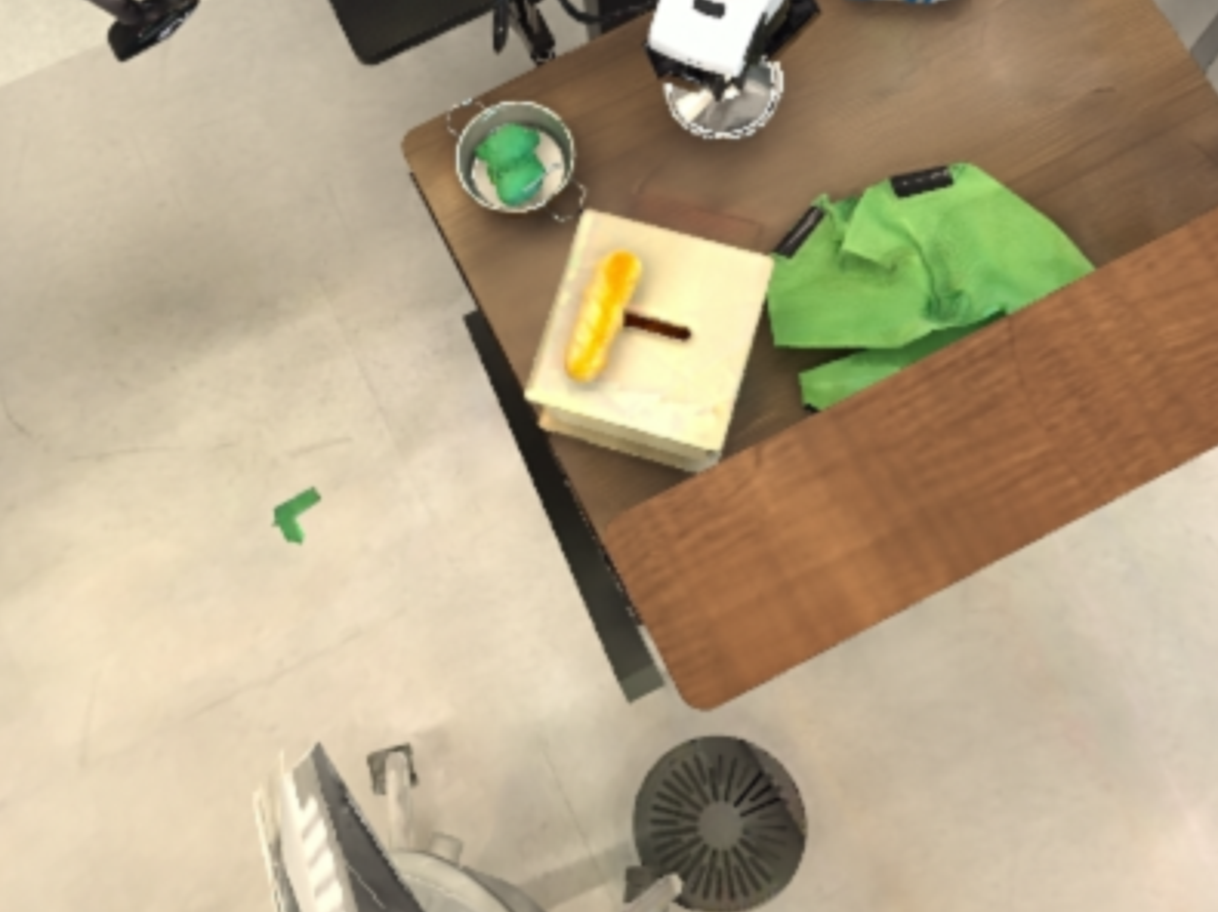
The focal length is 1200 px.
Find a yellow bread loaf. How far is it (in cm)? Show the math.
Location: (587, 355)
Edge pixels: (574, 381), (625, 251)
Size in the image = √((625 - 574)² + (381 - 251)²) = 140 px
Real size ≈ 10.2 cm
Depth = focal length × real size / size in the image = 1200 × 10.2 / 140 = 87.4 cm
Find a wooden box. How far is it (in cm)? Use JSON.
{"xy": [673, 383], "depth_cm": 86.7}
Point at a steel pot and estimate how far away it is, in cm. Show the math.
Location: (473, 134)
Edge pixels: (457, 157), (573, 163)
Size in the image = √((573 - 457)² + (163 - 157)²) = 116 px
Real size ≈ 9.9 cm
Depth = focal length × real size / size in the image = 1200 × 9.9 / 116 = 102.4 cm
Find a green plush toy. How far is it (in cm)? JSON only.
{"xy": [510, 167], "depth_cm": 99.3}
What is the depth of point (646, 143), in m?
1.024
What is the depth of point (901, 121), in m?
1.014
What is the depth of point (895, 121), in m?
1.014
